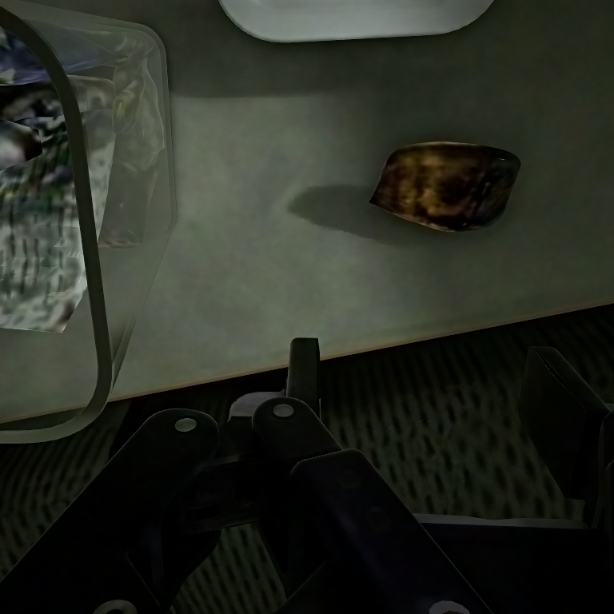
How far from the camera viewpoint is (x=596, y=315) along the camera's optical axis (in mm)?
441

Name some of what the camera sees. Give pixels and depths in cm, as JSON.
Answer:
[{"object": "clear storage bin", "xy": [49, 392], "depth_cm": 17.5}, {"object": "dark brown snack packet", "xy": [475, 181], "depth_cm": 24.2}]

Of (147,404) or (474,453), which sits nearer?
(474,453)

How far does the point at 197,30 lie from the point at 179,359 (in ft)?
0.51

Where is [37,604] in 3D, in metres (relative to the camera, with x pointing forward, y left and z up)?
(0.076, 0.033, -0.036)

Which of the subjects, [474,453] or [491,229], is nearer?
[491,229]

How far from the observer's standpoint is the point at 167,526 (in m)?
0.12

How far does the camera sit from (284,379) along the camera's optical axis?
0.47 metres

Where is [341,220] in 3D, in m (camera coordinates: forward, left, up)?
(0.289, -0.016, 0.041)

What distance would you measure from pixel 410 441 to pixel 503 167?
8.51 inches

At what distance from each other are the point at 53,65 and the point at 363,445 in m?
0.33

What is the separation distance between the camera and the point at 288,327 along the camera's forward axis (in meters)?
0.31

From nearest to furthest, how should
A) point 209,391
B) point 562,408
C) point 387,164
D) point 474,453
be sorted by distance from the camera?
1. point 562,408
2. point 387,164
3. point 474,453
4. point 209,391

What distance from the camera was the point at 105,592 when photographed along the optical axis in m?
0.08

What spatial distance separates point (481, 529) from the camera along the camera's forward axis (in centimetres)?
9.4

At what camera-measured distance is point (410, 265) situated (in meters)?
0.30

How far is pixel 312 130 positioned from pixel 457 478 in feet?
0.81

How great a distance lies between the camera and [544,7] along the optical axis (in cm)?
25.2
